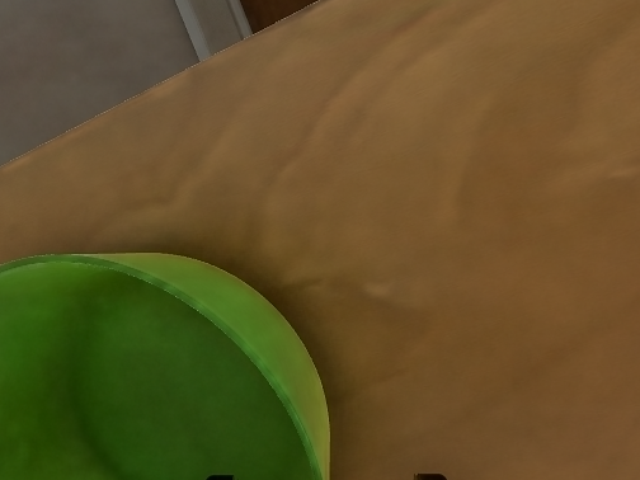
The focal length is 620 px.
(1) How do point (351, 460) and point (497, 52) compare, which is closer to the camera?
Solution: Point (497, 52).
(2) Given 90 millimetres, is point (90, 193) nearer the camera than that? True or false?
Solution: False.
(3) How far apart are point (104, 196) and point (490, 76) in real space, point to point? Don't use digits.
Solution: One hundred fifteen millimetres.
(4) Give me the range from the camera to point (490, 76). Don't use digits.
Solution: One hundred fifty-two millimetres.
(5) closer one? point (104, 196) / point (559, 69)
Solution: Point (559, 69).
